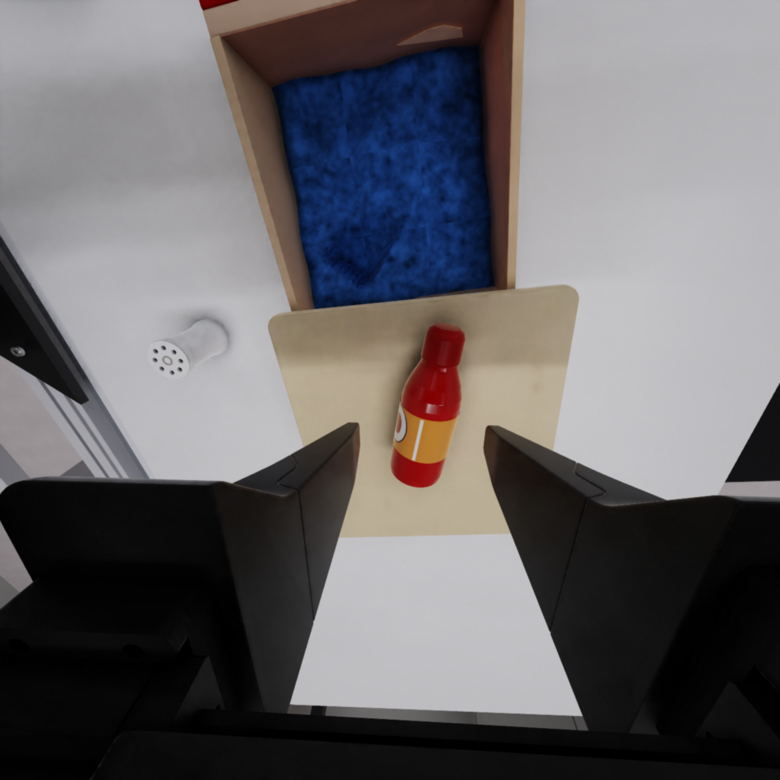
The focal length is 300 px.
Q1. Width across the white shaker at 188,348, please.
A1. 27 mm

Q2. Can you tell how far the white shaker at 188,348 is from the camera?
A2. 215 mm

